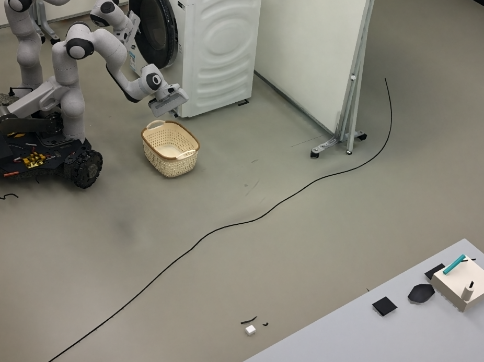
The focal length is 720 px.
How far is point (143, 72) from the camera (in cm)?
352.8
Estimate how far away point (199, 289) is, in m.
3.141
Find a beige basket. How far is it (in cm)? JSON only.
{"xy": [169, 166], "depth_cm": 360.5}
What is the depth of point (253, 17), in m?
3.923
